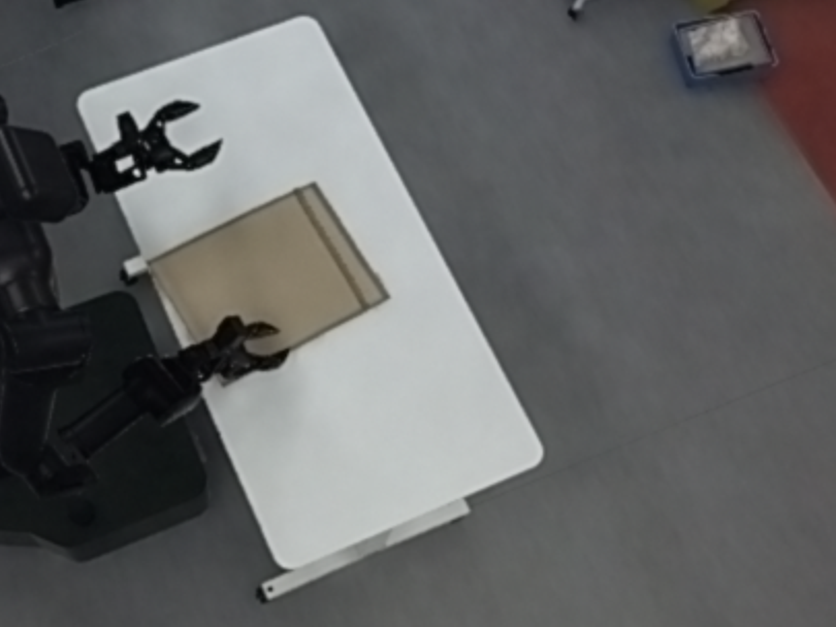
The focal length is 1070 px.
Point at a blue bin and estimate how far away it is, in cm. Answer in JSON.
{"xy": [696, 67], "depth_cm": 342.3}
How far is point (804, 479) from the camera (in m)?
3.040
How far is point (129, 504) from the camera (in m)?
2.633
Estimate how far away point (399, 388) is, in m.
2.245
